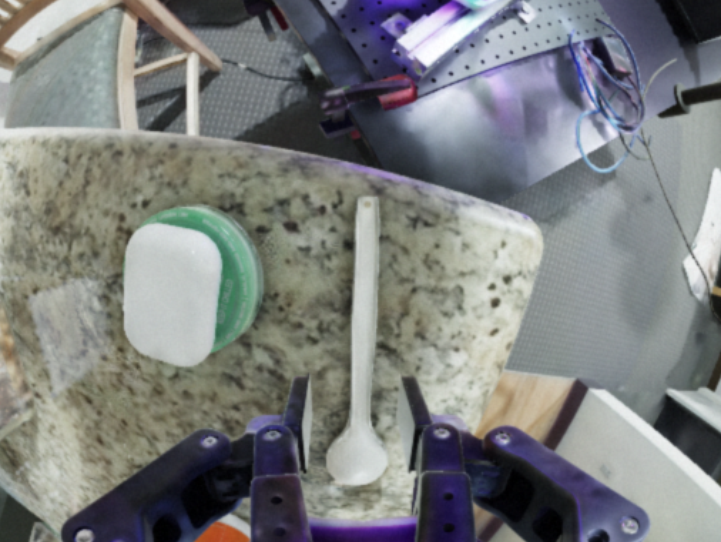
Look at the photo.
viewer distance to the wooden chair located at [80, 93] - 39.5 centimetres
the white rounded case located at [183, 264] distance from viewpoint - 10.9 centimetres
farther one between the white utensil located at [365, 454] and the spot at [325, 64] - The spot at [325, 64]
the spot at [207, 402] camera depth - 16.1 centimetres
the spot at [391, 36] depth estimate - 31.3 centimetres
